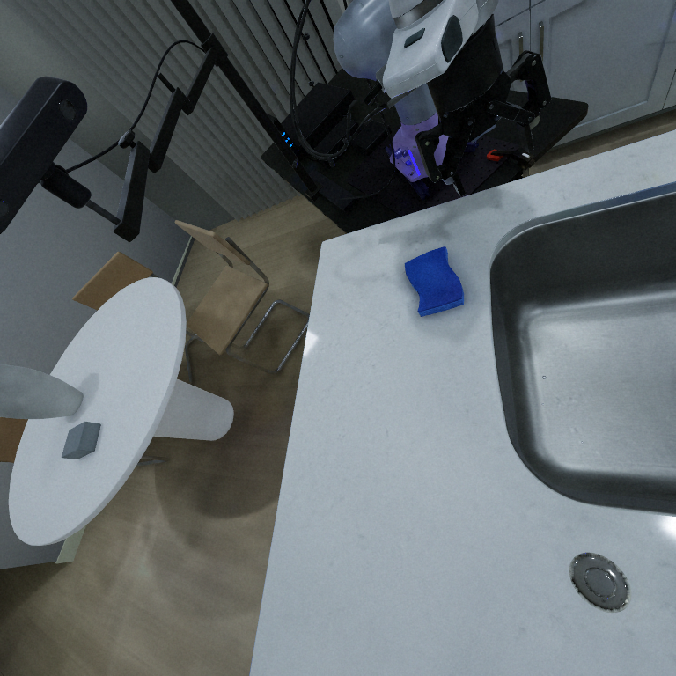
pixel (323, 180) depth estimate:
1.14 m.
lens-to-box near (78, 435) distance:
1.16 m.
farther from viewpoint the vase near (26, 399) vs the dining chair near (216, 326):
The dining chair.
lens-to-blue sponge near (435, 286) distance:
0.50 m.
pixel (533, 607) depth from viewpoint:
0.32 m.
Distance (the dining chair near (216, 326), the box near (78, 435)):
0.73 m.
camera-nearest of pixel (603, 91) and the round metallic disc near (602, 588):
The round metallic disc near (602, 588).
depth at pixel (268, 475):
1.64 m.
